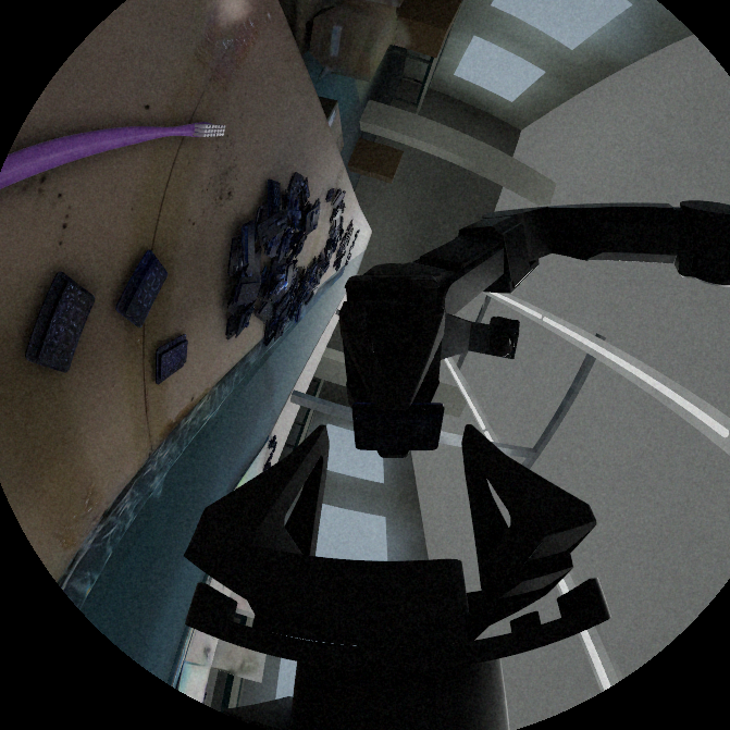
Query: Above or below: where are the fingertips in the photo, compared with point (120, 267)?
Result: Below
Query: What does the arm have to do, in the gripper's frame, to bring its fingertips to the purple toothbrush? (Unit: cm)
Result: left: 12.2, then up: 16.2, then forward: 6.1
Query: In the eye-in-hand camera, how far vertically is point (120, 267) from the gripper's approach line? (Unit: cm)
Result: up: 8.7
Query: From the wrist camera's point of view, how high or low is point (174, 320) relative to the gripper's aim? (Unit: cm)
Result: up: 2.6
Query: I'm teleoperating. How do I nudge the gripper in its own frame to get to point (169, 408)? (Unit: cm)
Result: left: 21.0, then down: 5.4, then forward: 5.8
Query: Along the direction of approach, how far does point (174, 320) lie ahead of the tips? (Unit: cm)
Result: 7.9
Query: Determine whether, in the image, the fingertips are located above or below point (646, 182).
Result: Below
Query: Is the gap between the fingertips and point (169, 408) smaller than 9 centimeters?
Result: No
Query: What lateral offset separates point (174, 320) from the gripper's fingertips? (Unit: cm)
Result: left: 18.1
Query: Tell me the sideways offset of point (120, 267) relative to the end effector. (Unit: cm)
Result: left: 15.9
